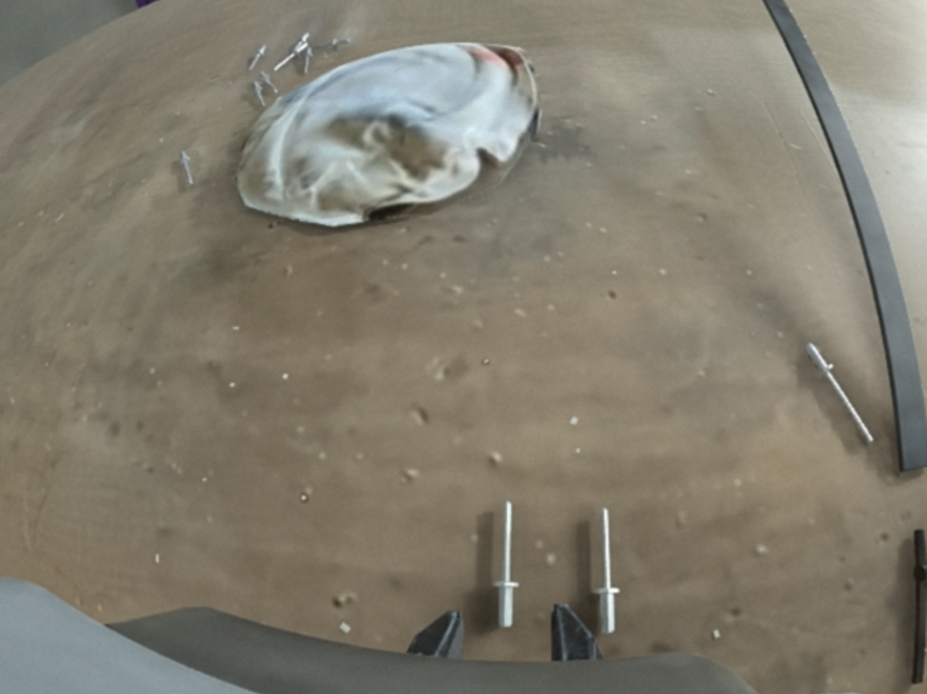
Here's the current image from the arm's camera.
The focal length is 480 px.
* **gripper advance to level with the silver rivet located at (506, 601):** 0.5 inches
* **the long black bar located at (889, 317) side relative to gripper (left/right):** right
* **required gripper move to reach the surface at (819, 102):** right 6.3 inches / up 6.6 inches / forward 5.3 inches
* **fingertip-to-surface at (417, 54) displacement:** left 2.1 inches / up 7.4 inches / forward 5.7 inches
